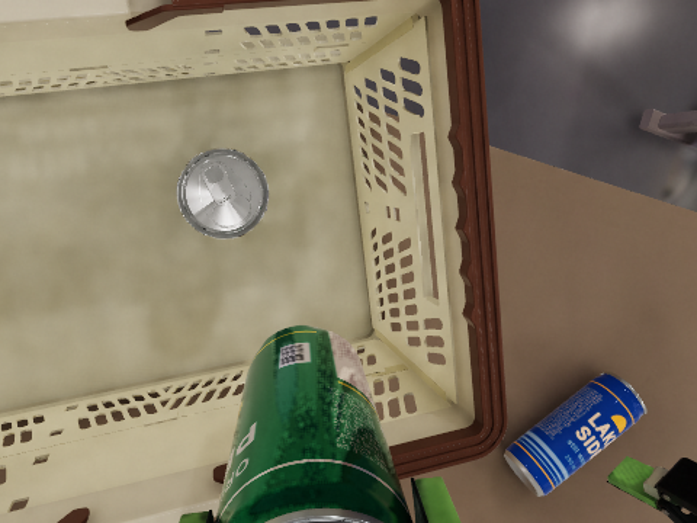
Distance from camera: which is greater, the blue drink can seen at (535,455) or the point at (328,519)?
the blue drink can seen at (535,455)

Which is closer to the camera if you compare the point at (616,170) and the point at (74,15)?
the point at (74,15)

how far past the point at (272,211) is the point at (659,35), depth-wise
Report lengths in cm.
110.5cm

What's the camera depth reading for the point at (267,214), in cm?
44.3cm

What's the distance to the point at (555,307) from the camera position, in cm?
54.1cm

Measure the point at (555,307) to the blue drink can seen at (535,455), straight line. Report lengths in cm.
14.4cm

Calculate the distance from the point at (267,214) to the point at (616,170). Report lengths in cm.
143.6cm

